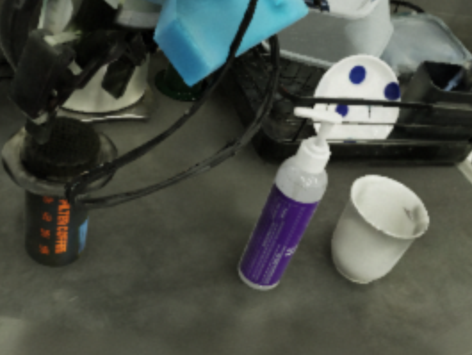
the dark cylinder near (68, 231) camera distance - 21.4 inches
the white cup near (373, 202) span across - 3.1 inches
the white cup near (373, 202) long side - 4.7 inches
